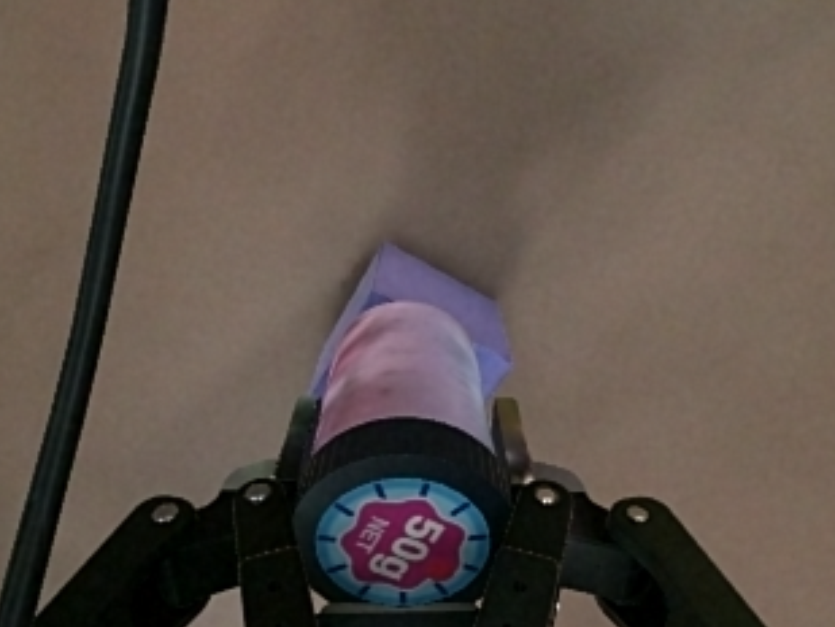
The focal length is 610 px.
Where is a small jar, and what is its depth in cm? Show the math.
Position in the image: (398, 368)
Edges: (329, 378), (480, 376)
Apparent size = √((480 − 329)² + (378 − 376)²) = 151 px
Real size ≈ 4.3 cm
Depth = focal length × real size ÷ apparent size = 610 × 4.3 ÷ 151 = 17.4 cm
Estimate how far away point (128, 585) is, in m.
0.12
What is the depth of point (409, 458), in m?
0.13
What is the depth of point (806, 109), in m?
0.25
